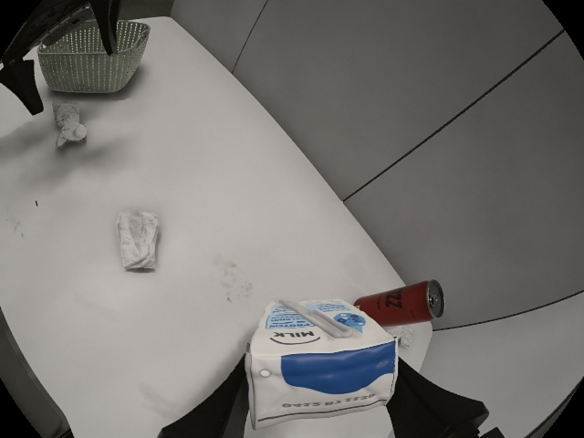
to reach the red drink can at (425, 299) do the jaws go right?
=> Yes
How much more forward travel do the fingers need to be level with the red drink can at (425, 299)? Don't use digits.
=> Twelve centimetres
